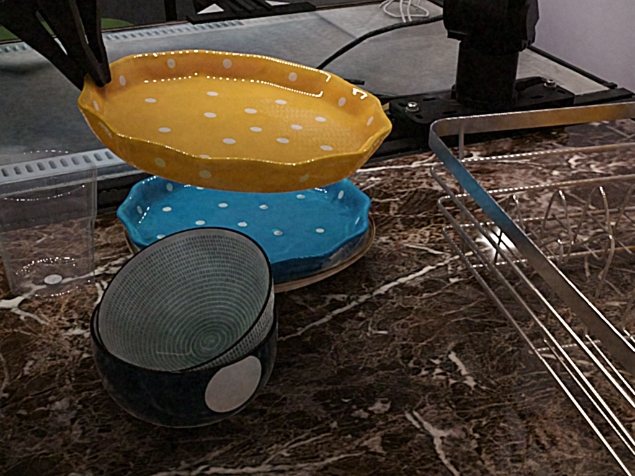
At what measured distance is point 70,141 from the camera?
95.5 cm

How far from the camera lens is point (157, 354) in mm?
596

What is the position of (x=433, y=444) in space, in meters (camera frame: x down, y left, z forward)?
(0.126, -0.070, 0.573)

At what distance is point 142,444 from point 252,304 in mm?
109

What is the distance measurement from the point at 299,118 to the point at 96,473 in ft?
0.85

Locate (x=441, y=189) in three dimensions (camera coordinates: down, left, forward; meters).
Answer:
(-0.046, -0.116, 0.880)

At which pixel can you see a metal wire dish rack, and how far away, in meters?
(492,207), 0.609 meters

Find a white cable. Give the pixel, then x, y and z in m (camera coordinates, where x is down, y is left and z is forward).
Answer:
[419, 7], at (-0.336, -0.149, 1.372)

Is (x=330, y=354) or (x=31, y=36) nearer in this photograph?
(x=31, y=36)

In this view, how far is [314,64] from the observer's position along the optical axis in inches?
46.20

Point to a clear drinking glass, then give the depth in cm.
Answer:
(36, 253), 67.4 cm

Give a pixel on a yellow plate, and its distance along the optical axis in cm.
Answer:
(229,130), 59.1 cm

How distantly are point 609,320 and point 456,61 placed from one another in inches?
22.64

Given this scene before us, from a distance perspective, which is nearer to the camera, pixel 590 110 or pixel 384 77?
pixel 590 110

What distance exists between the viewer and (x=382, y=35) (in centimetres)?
128.1

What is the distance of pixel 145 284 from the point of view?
61.2cm

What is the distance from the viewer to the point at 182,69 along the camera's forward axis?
26.23 inches

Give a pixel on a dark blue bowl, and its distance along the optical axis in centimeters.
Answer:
(170,404), 53.9 centimeters

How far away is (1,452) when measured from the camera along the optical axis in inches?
22.08

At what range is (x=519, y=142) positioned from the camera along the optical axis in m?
0.98

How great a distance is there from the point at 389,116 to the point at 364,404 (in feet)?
1.59

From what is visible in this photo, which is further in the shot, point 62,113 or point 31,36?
point 62,113
